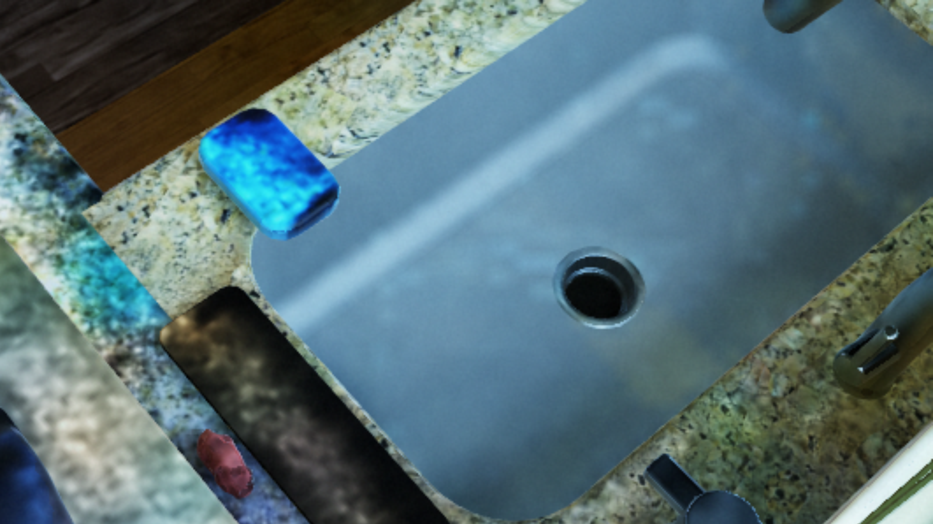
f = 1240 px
How far off is the drying mat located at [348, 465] from whoever took this picture? Roughly is fine.
Answer: 102 cm
What's the blue rounded block located at [248, 159]'s width? Roughly is fine.
Answer: 9 cm
